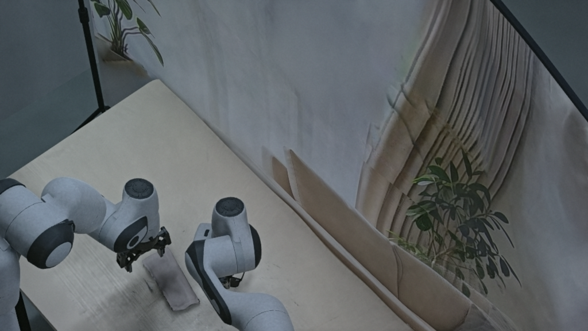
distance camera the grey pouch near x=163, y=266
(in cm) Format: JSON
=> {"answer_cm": 307}
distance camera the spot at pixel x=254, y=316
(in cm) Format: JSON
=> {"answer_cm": 255}
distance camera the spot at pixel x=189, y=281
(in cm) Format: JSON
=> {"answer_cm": 307}
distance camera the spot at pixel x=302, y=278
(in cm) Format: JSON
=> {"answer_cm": 309}
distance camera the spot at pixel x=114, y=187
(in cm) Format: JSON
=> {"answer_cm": 324}
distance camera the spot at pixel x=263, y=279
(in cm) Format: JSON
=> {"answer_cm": 309}
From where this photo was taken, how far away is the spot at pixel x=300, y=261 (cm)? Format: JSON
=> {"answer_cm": 313}
